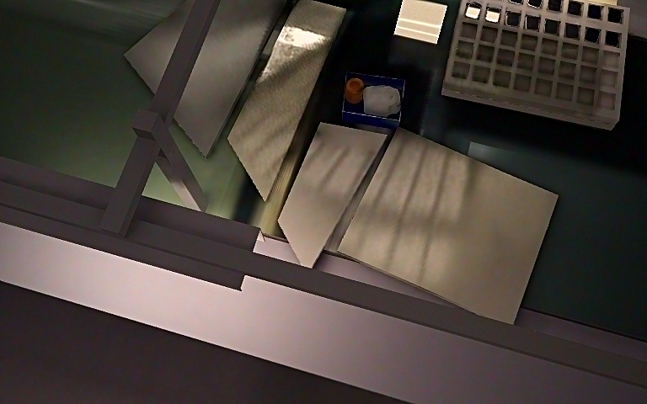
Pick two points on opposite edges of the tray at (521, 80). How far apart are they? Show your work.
True span: about 46.8 cm
Edges: (453, 32), (624, 66)
Span in pixels = sqrt((624 - 453)^2 + (66 - 32)^2) = 174 px
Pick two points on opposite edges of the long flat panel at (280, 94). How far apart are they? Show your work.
True span: about 16.0 cm
Edges: (254, 84), (306, 105)
Span in pixels = sqrt((306 - 254)^2 + (105 - 84)^2) = 56 px
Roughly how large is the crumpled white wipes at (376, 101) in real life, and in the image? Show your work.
True span: about 9.7 cm
Edges: (363, 101), (400, 101)
Span in pixels = 400 - 363 = 37 px
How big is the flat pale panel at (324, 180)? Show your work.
True span: about 36.0 cm
Edges: (289, 243), (354, 128)
Span in pixels = sqrt((354 - 289)^2 + (243 - 128)^2) = 132 px
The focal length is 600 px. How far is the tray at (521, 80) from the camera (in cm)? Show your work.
Depth = focal length * true span / span in pixels = 600 * 46.8 / 174 = 161.4 cm
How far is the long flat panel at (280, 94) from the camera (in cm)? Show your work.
Depth = focal length * true span / span in pixels = 600 * 16.0 / 56 = 171.4 cm
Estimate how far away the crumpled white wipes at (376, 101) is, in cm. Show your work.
Depth = focal length * true span / span in pixels = 600 * 9.7 / 37 = 157.3 cm
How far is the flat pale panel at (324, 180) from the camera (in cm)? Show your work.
Depth = focal length * true span / span in pixels = 600 * 36.0 / 132 = 163.6 cm
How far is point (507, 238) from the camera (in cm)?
151.5
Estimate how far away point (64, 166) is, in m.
1.610
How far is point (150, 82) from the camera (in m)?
1.669
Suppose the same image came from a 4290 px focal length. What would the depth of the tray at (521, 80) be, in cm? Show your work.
Depth = focal length * true span / span in pixels = 4290 * 46.8 / 174 = 1153.9 cm
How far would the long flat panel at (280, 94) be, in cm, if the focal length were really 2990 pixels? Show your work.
Depth = focal length * true span / span in pixels = 2990 * 16.0 / 56 = 854.3 cm
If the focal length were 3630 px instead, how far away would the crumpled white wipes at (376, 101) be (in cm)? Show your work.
Depth = focal length * true span / span in pixels = 3630 * 9.7 / 37 = 951.6 cm
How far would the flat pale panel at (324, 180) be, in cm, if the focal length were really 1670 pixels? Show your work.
Depth = focal length * true span / span in pixels = 1670 * 36.0 / 132 = 455.5 cm
